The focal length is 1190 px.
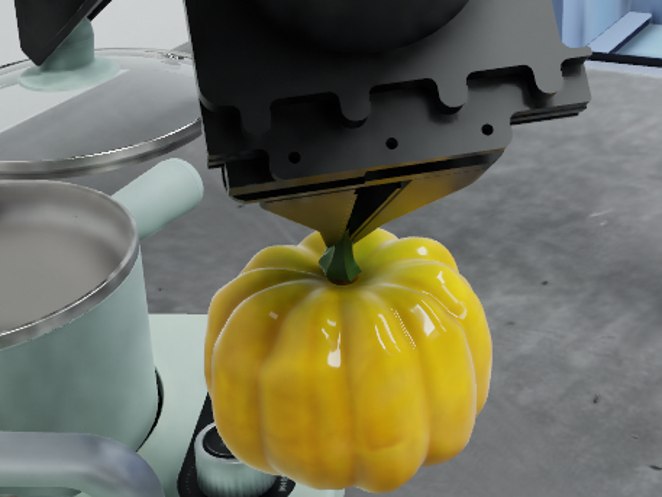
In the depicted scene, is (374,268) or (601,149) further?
(601,149)

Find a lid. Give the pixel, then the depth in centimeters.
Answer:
(76,110), 54.7 centimeters

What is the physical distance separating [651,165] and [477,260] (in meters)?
0.194

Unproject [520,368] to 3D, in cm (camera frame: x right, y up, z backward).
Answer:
(10.6, -6.7, -67.2)

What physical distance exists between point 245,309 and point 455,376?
5.8cm

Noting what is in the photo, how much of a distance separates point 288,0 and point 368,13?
16 mm

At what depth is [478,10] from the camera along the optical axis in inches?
9.52

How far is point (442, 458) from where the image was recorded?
32.7 cm

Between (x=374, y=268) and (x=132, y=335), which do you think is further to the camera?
(x=132, y=335)

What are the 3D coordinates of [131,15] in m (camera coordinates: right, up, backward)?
(-0.197, 0.230, -1.163)

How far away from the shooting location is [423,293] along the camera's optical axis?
0.321m

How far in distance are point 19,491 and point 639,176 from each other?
1.799 ft

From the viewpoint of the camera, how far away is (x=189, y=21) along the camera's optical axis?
9.24 inches

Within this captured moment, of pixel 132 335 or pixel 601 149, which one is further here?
pixel 601 149

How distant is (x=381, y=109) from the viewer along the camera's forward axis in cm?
24.2

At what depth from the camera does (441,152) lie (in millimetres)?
241

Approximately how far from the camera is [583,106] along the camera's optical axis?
25.0 cm

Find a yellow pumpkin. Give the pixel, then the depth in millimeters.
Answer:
(359,329), 306 millimeters

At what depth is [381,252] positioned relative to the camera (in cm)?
34.0
